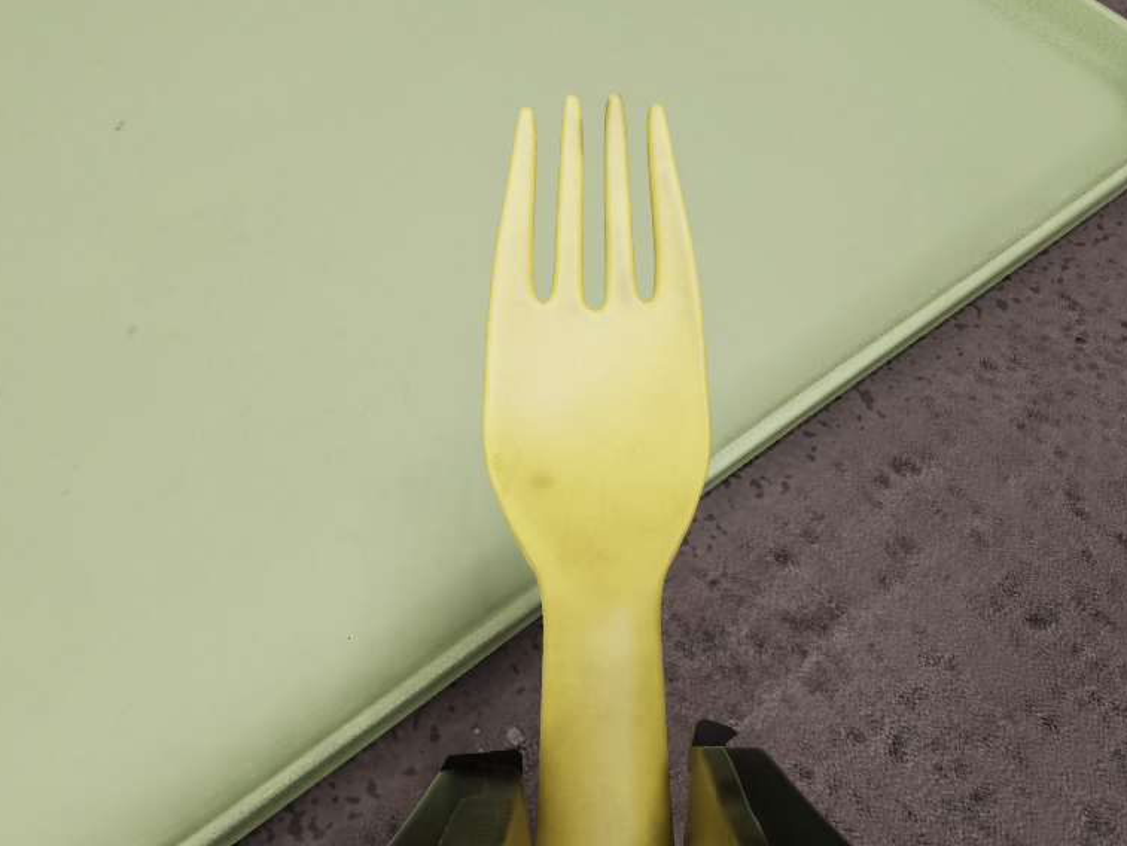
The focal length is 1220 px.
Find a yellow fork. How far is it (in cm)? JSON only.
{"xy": [597, 554], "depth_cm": 12.4}
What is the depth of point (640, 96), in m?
0.331
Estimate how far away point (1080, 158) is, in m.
0.327
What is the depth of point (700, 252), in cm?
29.6
